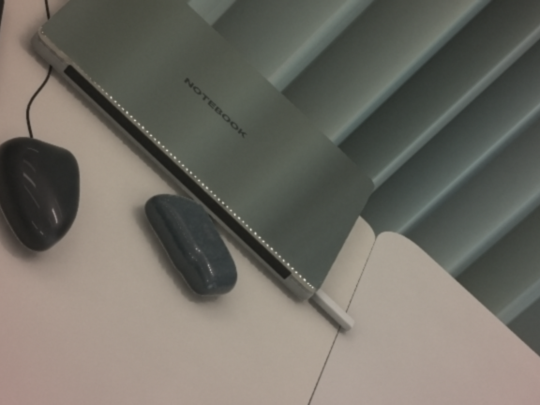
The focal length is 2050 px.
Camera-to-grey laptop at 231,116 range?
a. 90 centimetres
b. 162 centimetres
b
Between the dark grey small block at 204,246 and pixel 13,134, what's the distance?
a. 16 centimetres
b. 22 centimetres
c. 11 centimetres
a
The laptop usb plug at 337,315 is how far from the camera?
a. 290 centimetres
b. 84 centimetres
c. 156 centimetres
c
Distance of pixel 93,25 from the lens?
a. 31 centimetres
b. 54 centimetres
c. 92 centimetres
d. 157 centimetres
d
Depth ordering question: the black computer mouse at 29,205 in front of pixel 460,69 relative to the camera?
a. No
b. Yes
b
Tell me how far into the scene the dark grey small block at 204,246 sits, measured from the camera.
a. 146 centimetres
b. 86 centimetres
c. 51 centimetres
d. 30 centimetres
a
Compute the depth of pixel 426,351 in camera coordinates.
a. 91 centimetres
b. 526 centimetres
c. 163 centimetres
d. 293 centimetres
c
